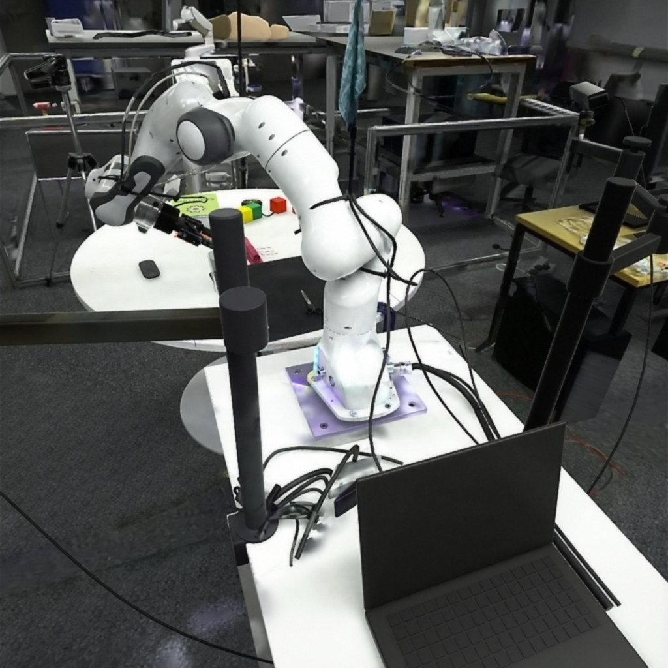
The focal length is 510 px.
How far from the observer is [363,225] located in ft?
2.81

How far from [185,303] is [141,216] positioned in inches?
10.83

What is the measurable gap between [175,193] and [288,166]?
0.51 metres

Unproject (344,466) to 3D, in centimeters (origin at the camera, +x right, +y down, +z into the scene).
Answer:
(1.8, 24.2, 92.3)

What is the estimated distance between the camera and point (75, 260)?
165.8 centimetres

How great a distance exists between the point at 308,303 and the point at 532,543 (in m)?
0.88

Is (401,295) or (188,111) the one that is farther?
(401,295)

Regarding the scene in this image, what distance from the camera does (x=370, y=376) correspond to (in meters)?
1.02

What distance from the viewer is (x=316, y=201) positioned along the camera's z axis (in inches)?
34.67

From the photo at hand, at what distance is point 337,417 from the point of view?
3.351ft

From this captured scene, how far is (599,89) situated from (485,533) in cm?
95.5

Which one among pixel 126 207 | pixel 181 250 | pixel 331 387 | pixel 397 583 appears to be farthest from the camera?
pixel 181 250

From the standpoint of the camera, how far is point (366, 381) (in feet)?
3.32

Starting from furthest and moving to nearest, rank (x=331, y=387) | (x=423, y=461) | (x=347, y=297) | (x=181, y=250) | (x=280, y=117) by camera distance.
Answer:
(x=181, y=250), (x=331, y=387), (x=347, y=297), (x=280, y=117), (x=423, y=461)

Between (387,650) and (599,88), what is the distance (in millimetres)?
1163

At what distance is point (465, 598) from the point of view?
0.74 m

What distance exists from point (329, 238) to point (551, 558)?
24.47 inches

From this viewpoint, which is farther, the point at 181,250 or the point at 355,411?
the point at 181,250

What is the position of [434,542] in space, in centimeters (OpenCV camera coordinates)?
(14.4, 29.8, 72.6)

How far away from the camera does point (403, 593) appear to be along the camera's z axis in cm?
73.8

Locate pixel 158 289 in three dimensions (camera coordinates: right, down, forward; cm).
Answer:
(-52.5, -13.2, 152.1)

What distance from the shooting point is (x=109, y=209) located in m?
1.16

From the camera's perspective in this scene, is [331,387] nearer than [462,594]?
No
